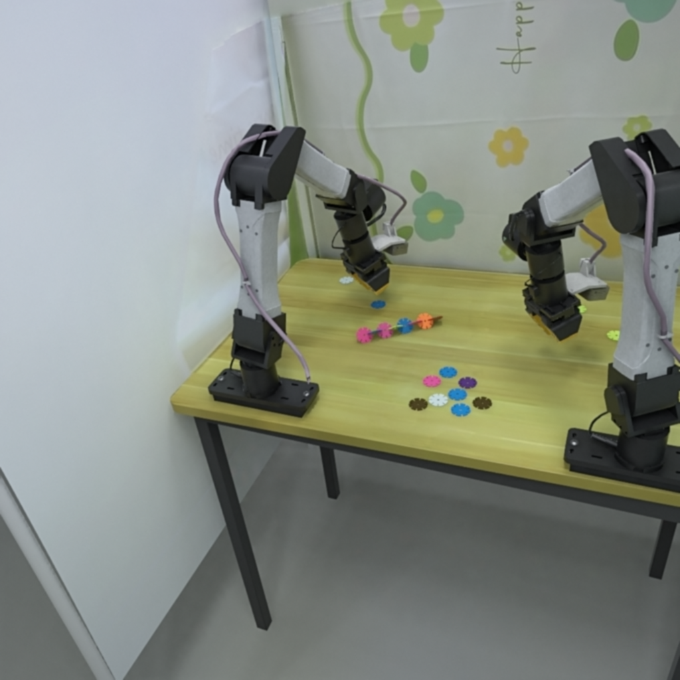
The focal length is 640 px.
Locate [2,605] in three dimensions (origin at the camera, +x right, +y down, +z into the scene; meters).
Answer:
(-0.921, 0.725, 1.743)

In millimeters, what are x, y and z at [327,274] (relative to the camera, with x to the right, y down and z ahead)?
(-30, -158, 1541)

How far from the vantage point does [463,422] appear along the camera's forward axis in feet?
3.457

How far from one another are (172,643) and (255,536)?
1.179ft

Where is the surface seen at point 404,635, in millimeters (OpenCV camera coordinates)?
(156, 718, 1549)

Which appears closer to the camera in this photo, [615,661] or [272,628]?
[615,661]

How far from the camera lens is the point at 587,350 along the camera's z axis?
3.870 ft

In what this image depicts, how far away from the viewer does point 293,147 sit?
0.996 m

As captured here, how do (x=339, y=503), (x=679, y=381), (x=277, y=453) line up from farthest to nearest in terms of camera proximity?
(x=277, y=453) → (x=339, y=503) → (x=679, y=381)

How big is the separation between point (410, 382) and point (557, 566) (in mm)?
845

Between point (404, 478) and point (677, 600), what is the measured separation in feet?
2.560

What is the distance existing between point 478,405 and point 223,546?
3.472ft

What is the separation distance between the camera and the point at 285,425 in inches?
43.18

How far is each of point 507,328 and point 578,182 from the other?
1.447ft

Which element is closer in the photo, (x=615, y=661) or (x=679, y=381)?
(x=679, y=381)

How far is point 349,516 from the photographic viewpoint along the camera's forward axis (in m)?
1.875

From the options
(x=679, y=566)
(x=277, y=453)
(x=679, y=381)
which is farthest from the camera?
(x=277, y=453)

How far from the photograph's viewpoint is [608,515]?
1.780m

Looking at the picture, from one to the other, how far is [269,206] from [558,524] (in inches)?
50.27

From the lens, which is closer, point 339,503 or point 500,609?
point 500,609

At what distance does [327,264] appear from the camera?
5.202 ft

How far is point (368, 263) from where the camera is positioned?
4.252 ft

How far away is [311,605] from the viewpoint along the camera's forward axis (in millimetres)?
1643
